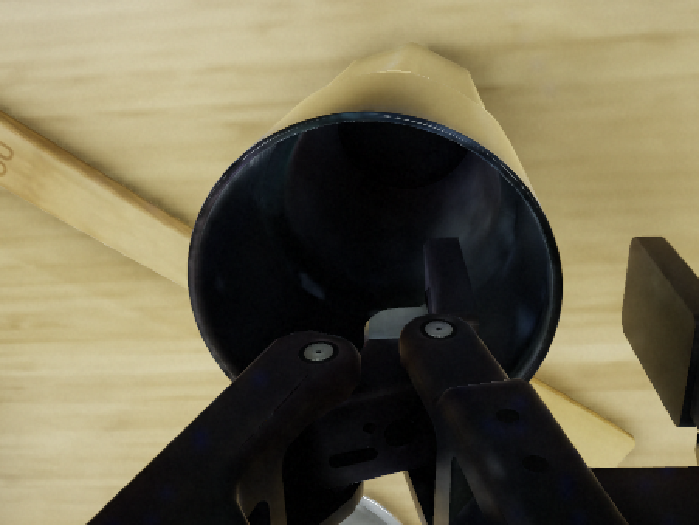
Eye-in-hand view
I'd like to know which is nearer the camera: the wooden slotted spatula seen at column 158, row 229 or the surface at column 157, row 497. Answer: The nearer one is the surface at column 157, row 497.
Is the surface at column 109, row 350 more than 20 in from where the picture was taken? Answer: no
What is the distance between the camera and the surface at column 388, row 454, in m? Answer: About 0.126 m from the camera.
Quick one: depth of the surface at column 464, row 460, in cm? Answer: 9.6 cm, roughly.
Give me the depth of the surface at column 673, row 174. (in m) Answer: Looks like 0.283 m.
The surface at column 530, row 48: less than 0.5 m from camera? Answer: yes
